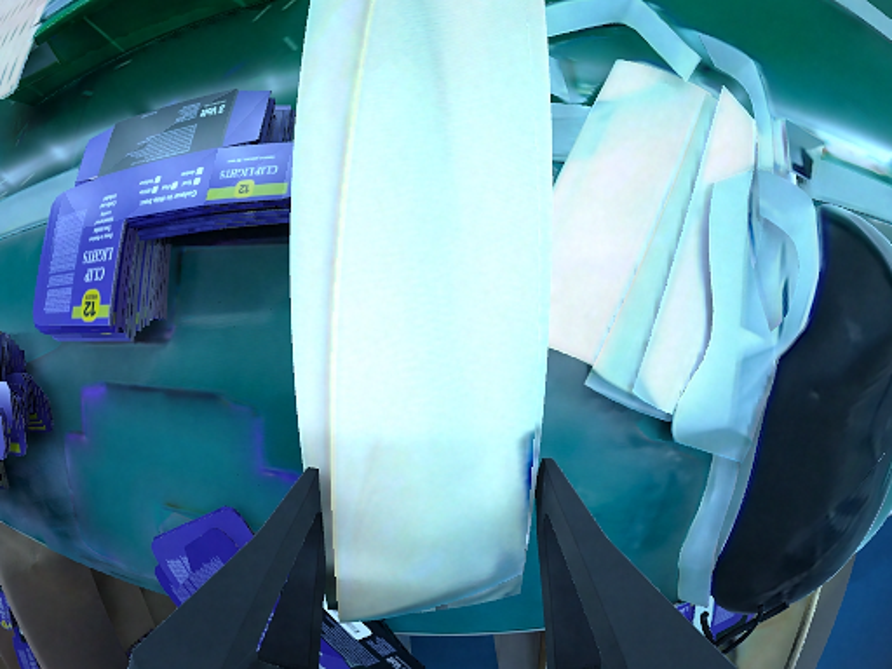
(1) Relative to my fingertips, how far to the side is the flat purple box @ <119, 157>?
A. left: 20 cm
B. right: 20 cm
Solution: A
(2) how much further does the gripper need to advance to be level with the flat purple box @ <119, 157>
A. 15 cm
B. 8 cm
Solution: A
